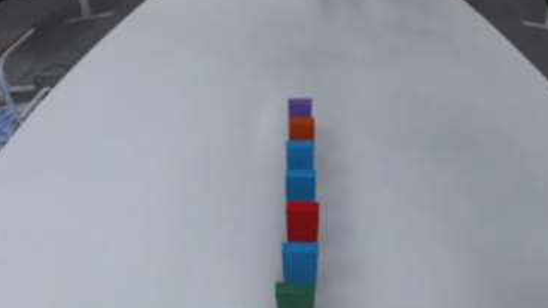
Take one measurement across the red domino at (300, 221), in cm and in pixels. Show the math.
True size ≈ 2.0 cm
Edges: (286, 221), (318, 221)
Size in the image = 318 - 286 = 32 px
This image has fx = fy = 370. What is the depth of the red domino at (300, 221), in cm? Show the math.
Distance = focal length · true size / size in the image = 370 · 2.0 / 32 = 23.1 cm
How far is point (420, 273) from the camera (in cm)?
24.0
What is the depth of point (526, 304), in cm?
21.5
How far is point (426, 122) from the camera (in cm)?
37.5
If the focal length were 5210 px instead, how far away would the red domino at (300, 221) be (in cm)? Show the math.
Distance = focal length · true size / size in the image = 5210 · 2.0 / 32 = 325.6 cm
